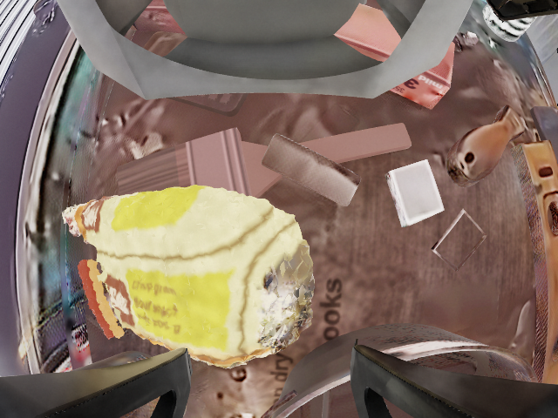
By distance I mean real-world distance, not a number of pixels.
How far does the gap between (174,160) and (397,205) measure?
181 millimetres

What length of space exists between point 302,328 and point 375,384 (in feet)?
0.379

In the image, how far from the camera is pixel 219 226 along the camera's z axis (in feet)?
0.488

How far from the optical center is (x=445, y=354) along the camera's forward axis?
14.9 centimetres

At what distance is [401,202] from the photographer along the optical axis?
18.4 cm

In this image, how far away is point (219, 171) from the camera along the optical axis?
0.653ft

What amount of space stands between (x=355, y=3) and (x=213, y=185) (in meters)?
0.190

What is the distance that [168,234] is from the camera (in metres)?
0.148

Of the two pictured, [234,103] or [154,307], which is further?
[234,103]

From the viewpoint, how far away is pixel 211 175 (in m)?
0.199

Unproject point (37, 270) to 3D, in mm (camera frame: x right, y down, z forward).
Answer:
(-187, 48, 142)

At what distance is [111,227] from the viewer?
0.514 ft

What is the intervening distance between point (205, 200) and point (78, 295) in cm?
18.1

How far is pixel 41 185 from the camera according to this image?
0.151 m

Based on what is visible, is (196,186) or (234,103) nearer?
(196,186)

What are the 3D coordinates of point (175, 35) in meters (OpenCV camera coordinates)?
(-0.112, -0.188, 0.229)

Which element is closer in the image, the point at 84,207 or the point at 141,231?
the point at 141,231
